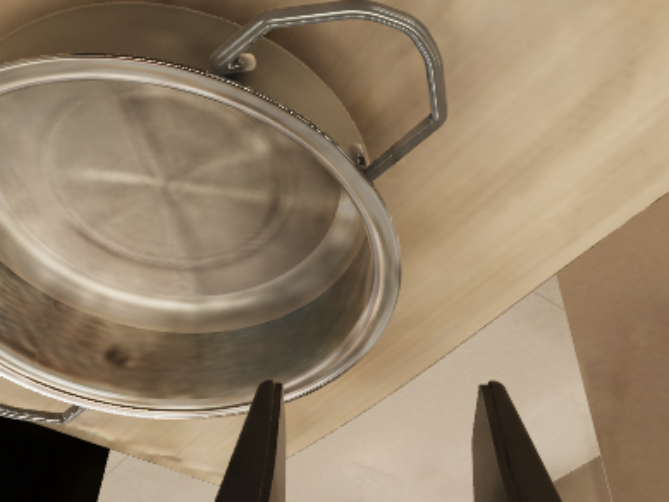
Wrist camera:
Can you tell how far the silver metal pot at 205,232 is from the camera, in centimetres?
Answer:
About 18.5 centimetres.
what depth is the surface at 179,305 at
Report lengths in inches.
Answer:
About 8.0 inches.
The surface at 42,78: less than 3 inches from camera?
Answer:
No.
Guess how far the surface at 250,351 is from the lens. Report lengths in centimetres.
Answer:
About 19.4 centimetres.
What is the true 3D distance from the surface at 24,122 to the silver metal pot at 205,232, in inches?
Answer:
About 1.8 inches.
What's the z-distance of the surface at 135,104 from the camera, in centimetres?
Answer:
About 15.9 centimetres.
